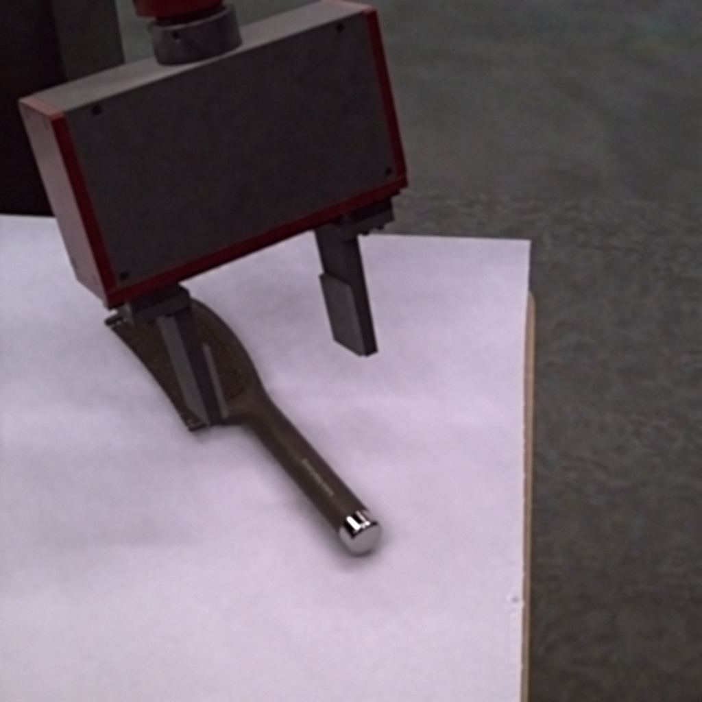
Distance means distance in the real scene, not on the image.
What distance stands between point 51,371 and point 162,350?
6.0cm

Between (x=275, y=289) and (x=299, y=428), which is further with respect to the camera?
(x=275, y=289)

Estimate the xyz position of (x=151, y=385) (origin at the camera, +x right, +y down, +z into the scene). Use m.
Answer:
(-0.106, 0.018, 0.694)

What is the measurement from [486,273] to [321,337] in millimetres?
105

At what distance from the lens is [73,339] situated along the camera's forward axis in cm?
72.0

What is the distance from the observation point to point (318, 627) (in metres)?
0.584

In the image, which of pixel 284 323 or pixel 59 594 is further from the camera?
pixel 284 323

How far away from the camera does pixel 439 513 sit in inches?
24.69

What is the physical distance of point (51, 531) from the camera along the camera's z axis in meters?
0.626

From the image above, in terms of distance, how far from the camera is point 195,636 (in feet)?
1.911

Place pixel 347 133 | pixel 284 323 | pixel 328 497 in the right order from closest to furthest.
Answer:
pixel 347 133, pixel 328 497, pixel 284 323

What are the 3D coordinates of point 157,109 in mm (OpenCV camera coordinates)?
(-77, -97, 524)

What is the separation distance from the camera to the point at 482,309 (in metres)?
0.726

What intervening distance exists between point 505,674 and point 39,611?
21.1 centimetres

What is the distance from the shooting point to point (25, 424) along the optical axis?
2.219 feet

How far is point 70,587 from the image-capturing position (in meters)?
0.603

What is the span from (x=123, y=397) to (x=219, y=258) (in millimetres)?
158
